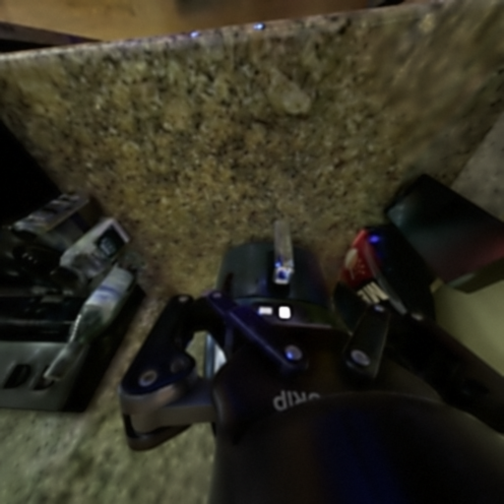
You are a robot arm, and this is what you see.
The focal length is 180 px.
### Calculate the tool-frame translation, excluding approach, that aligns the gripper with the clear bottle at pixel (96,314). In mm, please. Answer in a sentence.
To line the gripper up with the clear bottle at pixel (96,314) in its own frame, it should move 360 mm to the left and 168 mm down.

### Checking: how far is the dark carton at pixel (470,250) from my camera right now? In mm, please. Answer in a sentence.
The camera depth at the dark carton is 229 mm.

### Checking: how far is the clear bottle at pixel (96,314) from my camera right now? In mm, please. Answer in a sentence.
The camera depth at the clear bottle at pixel (96,314) is 391 mm.

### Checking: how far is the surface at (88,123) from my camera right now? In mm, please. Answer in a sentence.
The camera depth at the surface at (88,123) is 308 mm.

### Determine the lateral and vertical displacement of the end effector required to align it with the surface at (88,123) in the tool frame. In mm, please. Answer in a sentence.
To center the surface at (88,123) on the tool axis, the gripper moves 306 mm to the left and 190 mm up.

